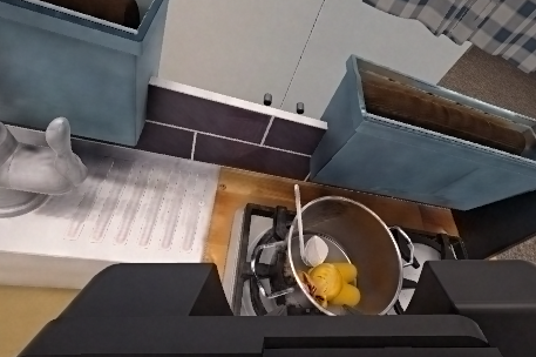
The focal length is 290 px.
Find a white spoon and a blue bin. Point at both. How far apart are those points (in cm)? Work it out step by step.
White spoon: pixel (312, 248), depth ≈ 27.0 cm
Blue bin: pixel (373, 153), depth ≈ 24.8 cm
Difference in the image plane ≈ 10.1 cm
Depth difference = 27.0 - 24.8 = 2.2 cm
Total distance = √(difference in the image plane² + depth difference²) = √(10.1² + 2.2²) = 10.3 cm
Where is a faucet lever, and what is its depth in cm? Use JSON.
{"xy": [40, 173], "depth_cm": 20.9}
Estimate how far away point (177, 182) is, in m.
0.302
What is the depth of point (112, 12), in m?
0.198
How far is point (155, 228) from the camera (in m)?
0.269
